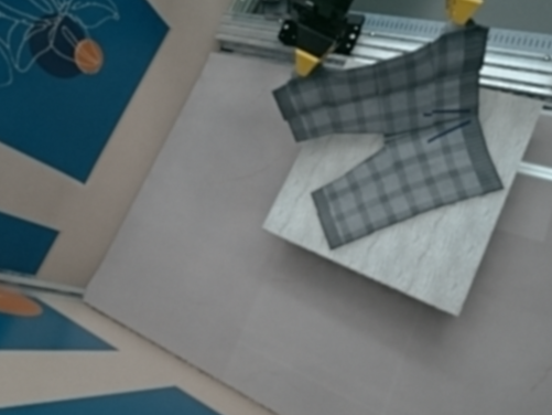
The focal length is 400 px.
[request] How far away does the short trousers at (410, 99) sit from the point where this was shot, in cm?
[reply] 64.1 cm
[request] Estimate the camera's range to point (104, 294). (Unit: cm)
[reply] 93.5 cm
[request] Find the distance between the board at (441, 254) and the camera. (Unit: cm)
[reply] 60.5 cm
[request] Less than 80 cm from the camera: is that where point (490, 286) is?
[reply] yes
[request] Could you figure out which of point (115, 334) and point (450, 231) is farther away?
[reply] point (115, 334)
